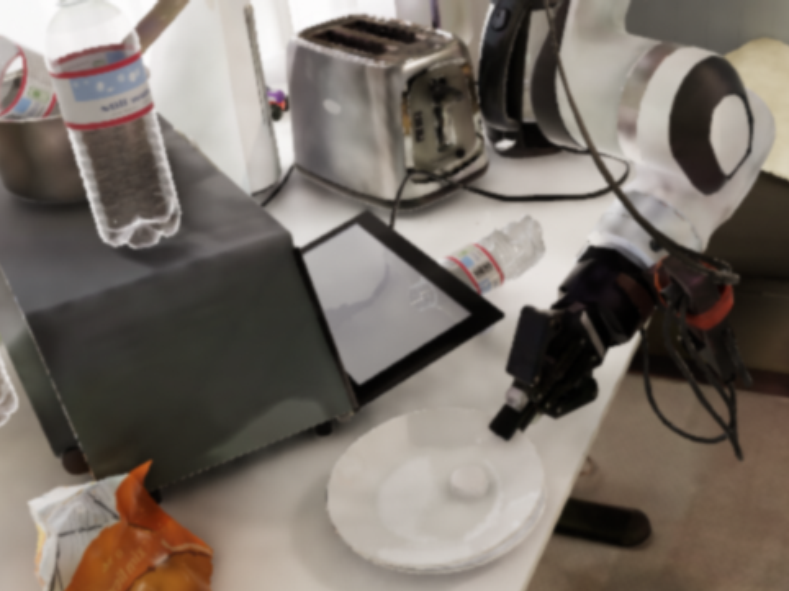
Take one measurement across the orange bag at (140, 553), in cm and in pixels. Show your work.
Physical size: about 11.8 cm
Endpoints: (39, 582), (197, 537)
Apparent size = sqrt((197 - 39)^2 + (582 - 537)^2) = 164 px
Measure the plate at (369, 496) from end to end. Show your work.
Physical size: about 16.9 cm
Endpoints: (327, 487), (543, 487)
Apparent size = 543 - 327 = 216 px
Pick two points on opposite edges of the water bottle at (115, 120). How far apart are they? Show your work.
Physical size: about 6.1 cm
Endpoints: (69, 131), (153, 111)
Apparent size = sqrt((153 - 69)^2 + (131 - 111)^2) = 86 px
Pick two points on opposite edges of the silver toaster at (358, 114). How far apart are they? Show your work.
Physical size: about 25.1 cm
Endpoints: (291, 126), (477, 94)
Apparent size = sqrt((477 - 291)^2 + (126 - 94)^2) = 189 px
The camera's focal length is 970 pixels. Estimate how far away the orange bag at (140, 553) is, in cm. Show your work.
Distance = focal length * physical size / apparent size = 970 * 11.8 / 164 = 69.8 cm
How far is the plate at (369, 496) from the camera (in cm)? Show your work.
Distance = focal length * physical size / apparent size = 970 * 16.9 / 216 = 75.9 cm
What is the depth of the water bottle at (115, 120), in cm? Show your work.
Distance = focal length * physical size / apparent size = 970 * 6.1 / 86 = 68.8 cm
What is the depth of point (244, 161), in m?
1.245
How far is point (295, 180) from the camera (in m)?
1.321
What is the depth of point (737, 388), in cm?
207.2
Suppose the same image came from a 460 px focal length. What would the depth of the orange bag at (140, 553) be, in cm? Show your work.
Distance = focal length * physical size / apparent size = 460 * 11.8 / 164 = 33.1 cm
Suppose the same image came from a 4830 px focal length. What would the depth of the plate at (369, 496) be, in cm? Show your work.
Distance = focal length * physical size / apparent size = 4830 * 16.9 / 216 = 377.9 cm
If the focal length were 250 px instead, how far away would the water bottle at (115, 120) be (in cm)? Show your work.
Distance = focal length * physical size / apparent size = 250 * 6.1 / 86 = 17.7 cm
